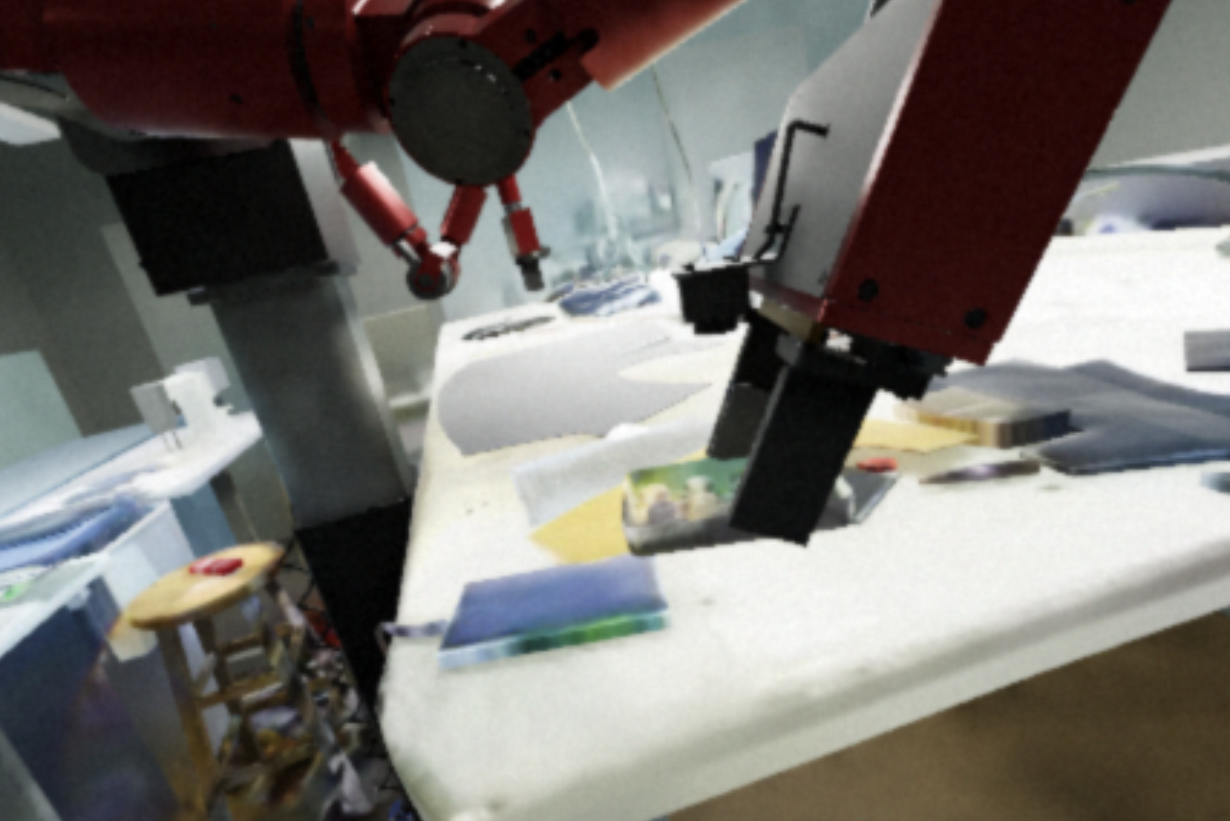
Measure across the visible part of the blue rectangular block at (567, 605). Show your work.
Real span ≈ 12.5 cm
Edges: (449, 627), (662, 588)
Apparent span = sqrt((662 - 449)^2 + (627 - 588)^2) = 217 px
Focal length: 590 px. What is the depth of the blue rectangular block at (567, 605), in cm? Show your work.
Distance from the camera = focal length * real span / apparent span = 590 * 12.5 / 217 = 34.0 cm
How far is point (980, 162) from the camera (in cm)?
13.2
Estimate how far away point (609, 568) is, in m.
0.36
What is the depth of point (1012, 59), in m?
0.12
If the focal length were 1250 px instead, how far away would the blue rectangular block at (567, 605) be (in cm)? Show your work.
Distance from the camera = focal length * real span / apparent span = 1250 * 12.5 / 217 = 72.0 cm
